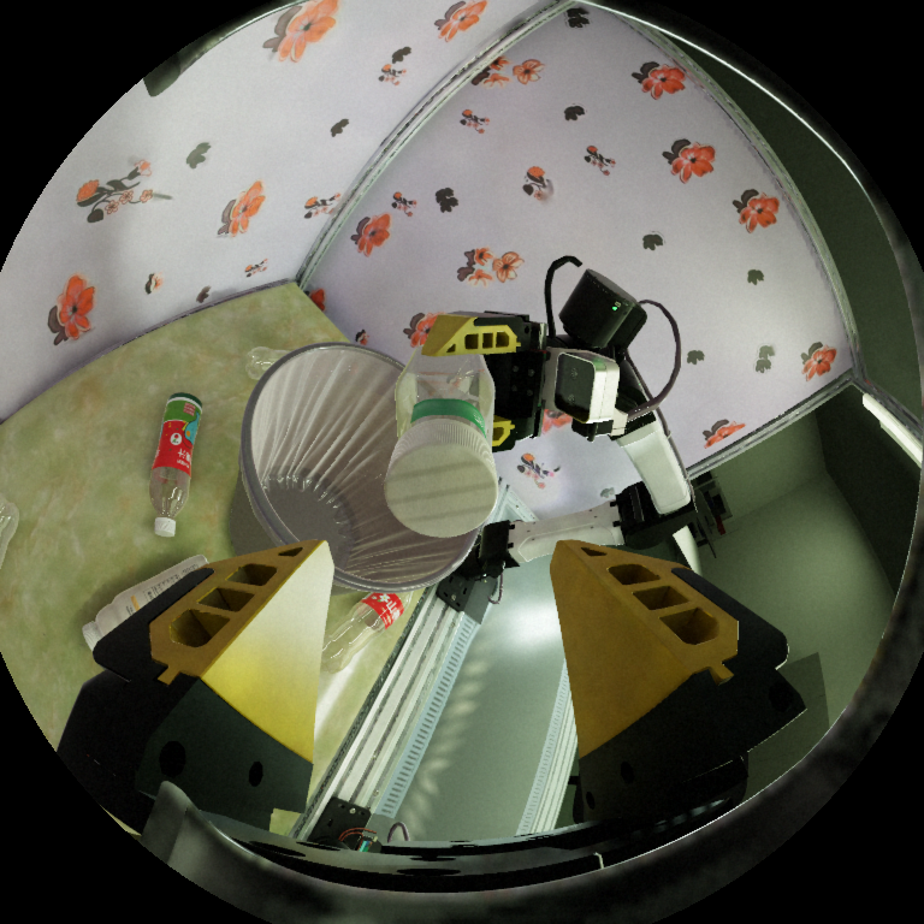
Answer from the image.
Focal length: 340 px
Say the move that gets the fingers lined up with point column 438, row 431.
0.1 centimetres left and 2.3 centimetres up
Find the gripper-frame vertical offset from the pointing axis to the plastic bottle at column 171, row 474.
10.8 centimetres down
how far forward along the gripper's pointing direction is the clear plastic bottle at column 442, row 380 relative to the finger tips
approximately 8.8 centimetres
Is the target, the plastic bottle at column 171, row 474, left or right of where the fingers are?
left
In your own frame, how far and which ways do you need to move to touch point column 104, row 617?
38.9 centimetres left, 17.7 centimetres down and 3.4 centimetres forward
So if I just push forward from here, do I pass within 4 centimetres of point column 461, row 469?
yep
